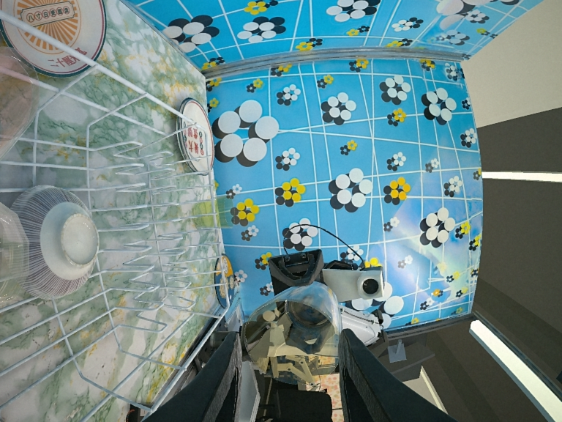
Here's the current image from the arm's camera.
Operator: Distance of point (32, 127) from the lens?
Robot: The depth is 17.7 cm.
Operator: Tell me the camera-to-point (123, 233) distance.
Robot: Somewhere near 34.2 cm.
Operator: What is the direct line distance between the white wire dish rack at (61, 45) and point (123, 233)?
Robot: ~28.9 cm
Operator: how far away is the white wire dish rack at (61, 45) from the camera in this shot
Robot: That's 11.2 cm.
